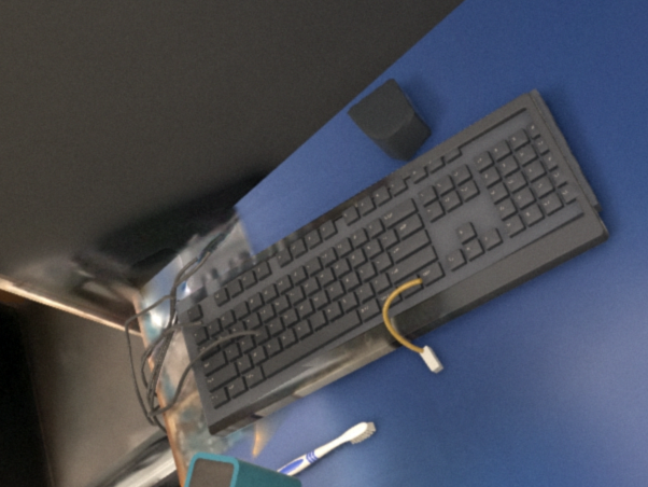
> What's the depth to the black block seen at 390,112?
0.834 m
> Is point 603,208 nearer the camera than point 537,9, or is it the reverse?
Point 603,208
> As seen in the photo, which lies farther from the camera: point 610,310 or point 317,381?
Point 317,381
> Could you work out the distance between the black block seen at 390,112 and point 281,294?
0.215 m
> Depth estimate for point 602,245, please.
0.706 m
